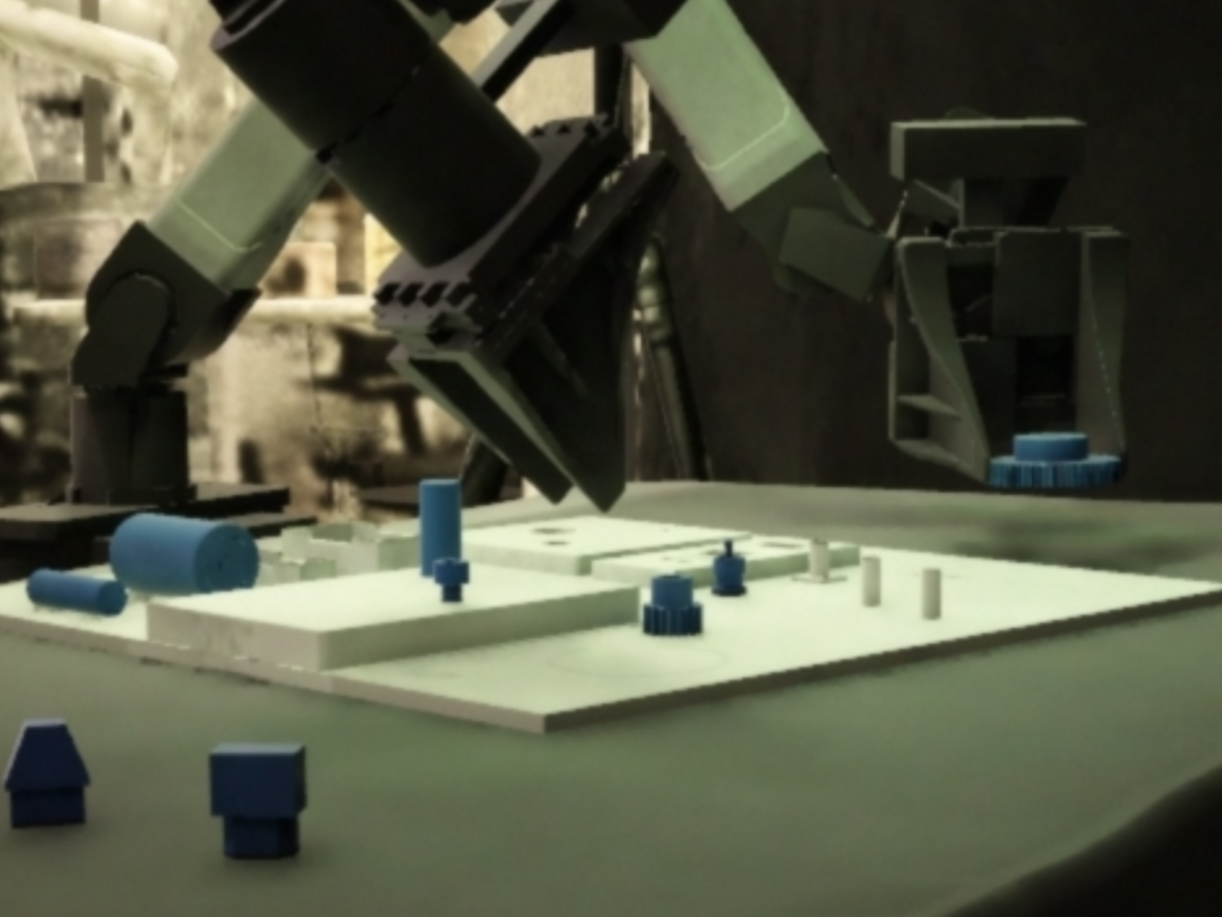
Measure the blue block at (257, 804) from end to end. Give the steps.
True span ≈ 2.8 cm
Endpoints: (257, 745), (257, 859)
Span in the image = 859 − 745 = 114 px
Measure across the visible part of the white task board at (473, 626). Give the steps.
True span ≈ 43.9 cm
Endpoints: (39, 636), (1185, 611)
Span in the image = √((1185 − 39)² + (636 − 611)²) = 1146 px
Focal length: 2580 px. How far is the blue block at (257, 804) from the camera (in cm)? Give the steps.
Distance = focal length × true span / span in the image = 2580 × 2.8 / 114 = 63.4 cm
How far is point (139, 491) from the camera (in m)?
1.362
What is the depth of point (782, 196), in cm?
130.0
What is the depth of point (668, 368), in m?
1.652
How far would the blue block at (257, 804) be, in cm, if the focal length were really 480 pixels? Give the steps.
Distance = focal length × true span / span in the image = 480 × 2.8 / 114 = 11.8 cm
